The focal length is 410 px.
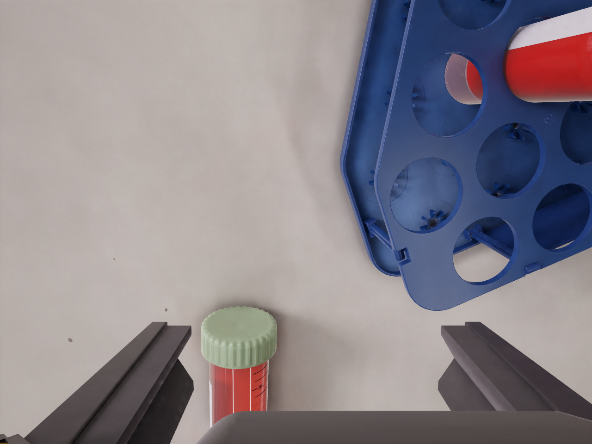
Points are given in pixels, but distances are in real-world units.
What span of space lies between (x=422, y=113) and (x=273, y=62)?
0.071 m

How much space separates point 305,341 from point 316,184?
82 mm

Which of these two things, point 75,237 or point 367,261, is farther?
point 367,261

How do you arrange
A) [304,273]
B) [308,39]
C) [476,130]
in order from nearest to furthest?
[476,130] < [308,39] < [304,273]

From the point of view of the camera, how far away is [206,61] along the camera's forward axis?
170 mm

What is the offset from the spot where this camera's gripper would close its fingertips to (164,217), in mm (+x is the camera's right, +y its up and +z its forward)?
(-65, 42, 47)

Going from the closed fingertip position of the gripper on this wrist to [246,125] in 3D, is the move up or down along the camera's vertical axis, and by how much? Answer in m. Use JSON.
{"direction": "up", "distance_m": 0.082}

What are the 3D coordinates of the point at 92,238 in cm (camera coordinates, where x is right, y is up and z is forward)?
(-9.0, -0.7, 18.1)

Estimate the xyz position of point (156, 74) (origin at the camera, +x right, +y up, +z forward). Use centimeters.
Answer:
(-5.7, 6.1, 16.8)

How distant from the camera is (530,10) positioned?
0.141 m

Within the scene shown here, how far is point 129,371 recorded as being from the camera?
0.096 meters

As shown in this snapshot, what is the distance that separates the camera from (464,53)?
0.464ft

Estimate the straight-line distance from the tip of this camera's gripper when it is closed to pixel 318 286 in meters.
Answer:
0.069

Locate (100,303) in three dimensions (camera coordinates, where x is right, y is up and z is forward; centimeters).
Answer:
(-9.0, -3.7, 18.9)

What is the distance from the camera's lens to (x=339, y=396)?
0.740 ft

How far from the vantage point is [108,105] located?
168mm

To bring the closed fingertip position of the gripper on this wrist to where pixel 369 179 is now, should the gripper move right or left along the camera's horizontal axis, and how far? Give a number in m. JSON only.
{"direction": "right", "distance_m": 0.028}

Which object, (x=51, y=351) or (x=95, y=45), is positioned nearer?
(x=95, y=45)

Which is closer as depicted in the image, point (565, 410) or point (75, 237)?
point (565, 410)

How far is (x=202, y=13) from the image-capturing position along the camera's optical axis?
16.5 centimetres

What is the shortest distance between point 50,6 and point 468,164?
16.9 cm

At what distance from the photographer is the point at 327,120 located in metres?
0.185

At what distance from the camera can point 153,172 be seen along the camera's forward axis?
7.01 inches

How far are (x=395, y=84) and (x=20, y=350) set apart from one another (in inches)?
7.82

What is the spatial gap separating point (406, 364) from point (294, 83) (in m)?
0.160

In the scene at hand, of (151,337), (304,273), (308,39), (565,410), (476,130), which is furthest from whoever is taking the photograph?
(304,273)

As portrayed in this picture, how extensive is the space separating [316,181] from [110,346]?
0.411 feet
